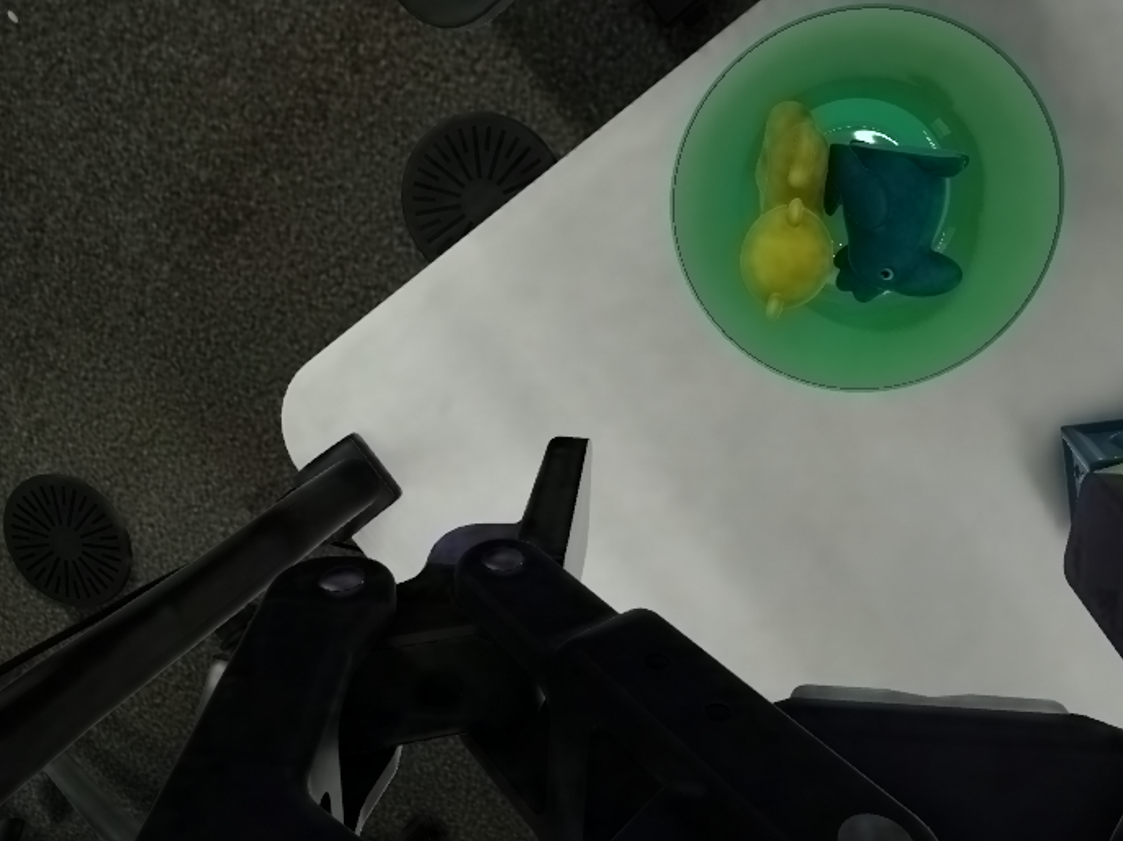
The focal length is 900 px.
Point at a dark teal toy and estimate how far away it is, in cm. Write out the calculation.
Pixel: (883, 215)
Opposite edges: (889, 291), (899, 144)
Span in pixels = √((899 − 889)² + (291 − 144)²) = 147 px
Actual span ≈ 6.4 cm
Distance from the camera = focal length × actual span / span in pixels = 900 × 6.4 / 147 = 39.2 cm
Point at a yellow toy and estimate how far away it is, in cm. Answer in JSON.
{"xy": [783, 238], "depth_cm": 36.5}
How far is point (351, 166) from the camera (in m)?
1.139
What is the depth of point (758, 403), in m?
0.465
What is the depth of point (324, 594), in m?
0.103
